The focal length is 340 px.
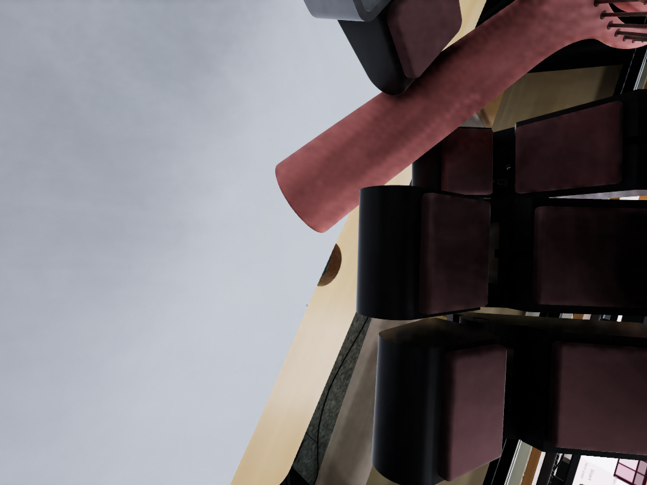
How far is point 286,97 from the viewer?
26.9cm

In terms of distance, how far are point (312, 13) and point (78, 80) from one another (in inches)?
6.18

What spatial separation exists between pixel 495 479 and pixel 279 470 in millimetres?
672

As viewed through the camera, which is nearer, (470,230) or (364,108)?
(470,230)

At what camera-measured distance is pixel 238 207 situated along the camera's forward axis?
10.16 inches

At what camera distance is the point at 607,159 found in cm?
10.0

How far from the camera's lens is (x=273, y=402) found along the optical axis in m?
0.353

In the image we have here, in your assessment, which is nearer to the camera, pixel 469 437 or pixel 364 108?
pixel 469 437

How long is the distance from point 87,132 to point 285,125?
0.137 metres

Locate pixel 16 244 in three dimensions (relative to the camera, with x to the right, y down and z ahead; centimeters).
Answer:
(-15.8, 0.1, 17.4)

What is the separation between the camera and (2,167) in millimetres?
165

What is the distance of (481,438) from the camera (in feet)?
0.223

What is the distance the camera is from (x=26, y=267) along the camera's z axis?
0.585 ft

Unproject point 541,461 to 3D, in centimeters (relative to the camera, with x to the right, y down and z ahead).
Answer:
(68.8, 69.4, 108.9)

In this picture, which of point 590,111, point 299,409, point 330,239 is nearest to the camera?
point 590,111

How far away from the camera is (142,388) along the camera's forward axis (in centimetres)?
23.4

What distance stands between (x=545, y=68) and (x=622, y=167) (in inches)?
51.73
